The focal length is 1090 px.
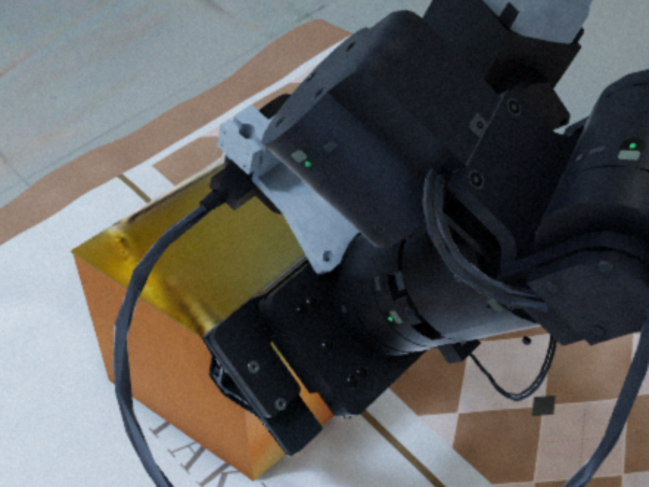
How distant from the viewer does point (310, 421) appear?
48.8cm

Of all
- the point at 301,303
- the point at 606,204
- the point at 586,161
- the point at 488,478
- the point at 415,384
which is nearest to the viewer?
the point at 606,204

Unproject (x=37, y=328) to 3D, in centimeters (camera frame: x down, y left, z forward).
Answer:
(5.3, 18.1, 69.0)

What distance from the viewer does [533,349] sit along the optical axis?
67.7 centimetres

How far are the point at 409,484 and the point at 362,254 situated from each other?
0.694 ft

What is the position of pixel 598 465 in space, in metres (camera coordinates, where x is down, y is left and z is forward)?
(0.073, -0.090, 0.358)

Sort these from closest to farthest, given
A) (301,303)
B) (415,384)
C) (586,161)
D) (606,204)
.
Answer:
(606,204)
(586,161)
(301,303)
(415,384)

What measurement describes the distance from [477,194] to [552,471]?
1.016ft

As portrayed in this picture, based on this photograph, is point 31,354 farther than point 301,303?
Yes

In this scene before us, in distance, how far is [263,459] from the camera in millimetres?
616

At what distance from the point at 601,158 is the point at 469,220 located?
5.8cm

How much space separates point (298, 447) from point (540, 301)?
16.6 cm

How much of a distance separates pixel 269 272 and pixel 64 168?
281 millimetres

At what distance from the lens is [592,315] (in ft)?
1.133

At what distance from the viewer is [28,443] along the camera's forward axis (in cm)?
64.3

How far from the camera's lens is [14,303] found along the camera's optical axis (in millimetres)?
700

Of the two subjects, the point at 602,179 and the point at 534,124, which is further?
the point at 534,124

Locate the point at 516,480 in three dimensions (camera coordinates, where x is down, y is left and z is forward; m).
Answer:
(0.135, -0.110, 0.620)

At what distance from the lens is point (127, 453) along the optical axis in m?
0.638

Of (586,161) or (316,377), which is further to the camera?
(316,377)

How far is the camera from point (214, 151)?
79.0cm

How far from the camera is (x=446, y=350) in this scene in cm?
45.0

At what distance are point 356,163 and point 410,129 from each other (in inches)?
0.97
